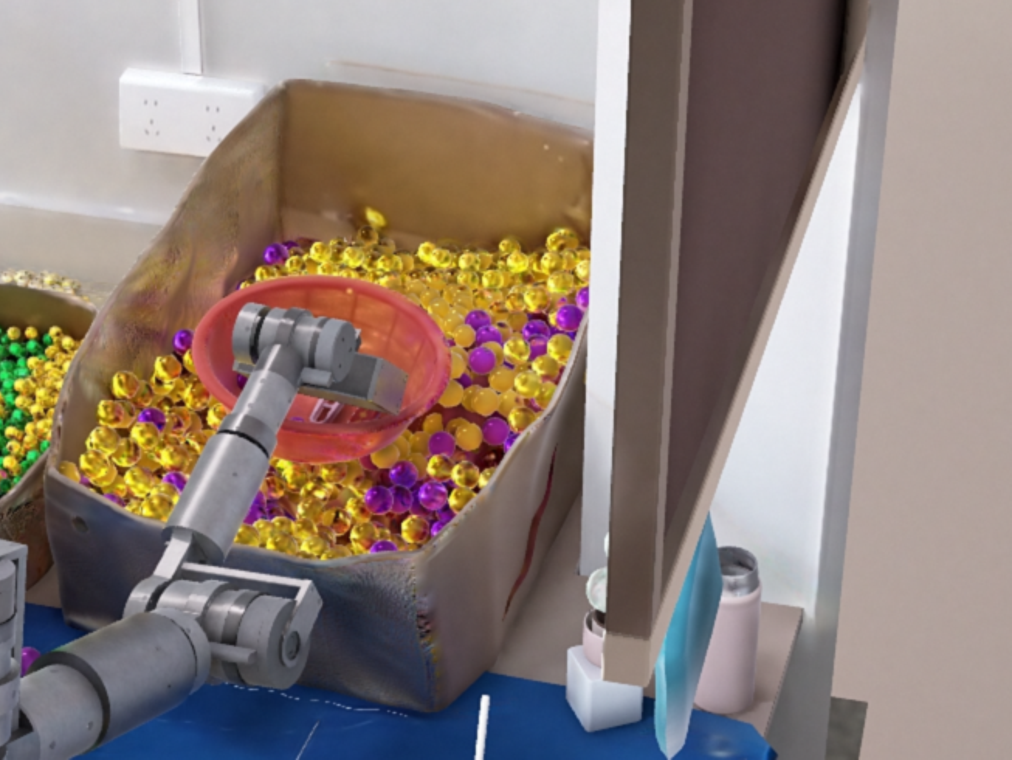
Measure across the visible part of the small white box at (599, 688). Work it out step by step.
True size ≈ 7.6 cm
Endpoints: (567, 687), (642, 690)
Apparent size = √((642 − 567)² + (690 − 687)²) = 75 px
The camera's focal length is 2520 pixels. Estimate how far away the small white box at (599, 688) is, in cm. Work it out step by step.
Distance from the camera = focal length × true size ÷ apparent size = 2520 × 7.6 ÷ 75 = 255.4 cm
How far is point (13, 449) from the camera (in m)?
2.635
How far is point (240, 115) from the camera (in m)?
2.964
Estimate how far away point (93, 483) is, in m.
2.497
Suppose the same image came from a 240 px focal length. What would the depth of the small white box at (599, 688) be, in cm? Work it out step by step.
Distance from the camera = focal length × true size ÷ apparent size = 240 × 7.6 ÷ 75 = 24.3 cm
